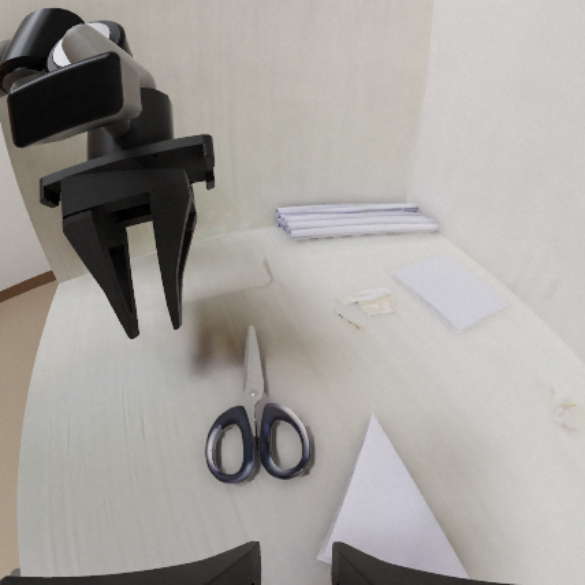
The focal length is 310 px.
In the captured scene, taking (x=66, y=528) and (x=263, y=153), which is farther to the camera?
(x=263, y=153)

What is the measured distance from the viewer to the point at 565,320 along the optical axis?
0.24m

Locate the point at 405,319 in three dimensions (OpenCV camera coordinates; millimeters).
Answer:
(100, 22, 266)

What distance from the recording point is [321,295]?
290 mm

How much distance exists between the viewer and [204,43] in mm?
241

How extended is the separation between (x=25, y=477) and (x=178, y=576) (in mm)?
222

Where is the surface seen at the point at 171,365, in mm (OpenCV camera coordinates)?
(-94, 54, 225)

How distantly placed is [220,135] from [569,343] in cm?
43.1

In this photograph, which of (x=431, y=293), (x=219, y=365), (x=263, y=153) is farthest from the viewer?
(x=263, y=153)

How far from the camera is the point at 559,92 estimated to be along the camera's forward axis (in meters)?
0.18

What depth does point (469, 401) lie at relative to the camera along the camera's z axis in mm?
197

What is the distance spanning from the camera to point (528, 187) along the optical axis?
0.26 metres

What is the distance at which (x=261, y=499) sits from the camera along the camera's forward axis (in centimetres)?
14.8

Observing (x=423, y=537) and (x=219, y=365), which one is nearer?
(x=423, y=537)

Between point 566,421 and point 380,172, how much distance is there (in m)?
0.37

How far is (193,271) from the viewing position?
32.5cm

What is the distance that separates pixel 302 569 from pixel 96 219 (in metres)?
0.21
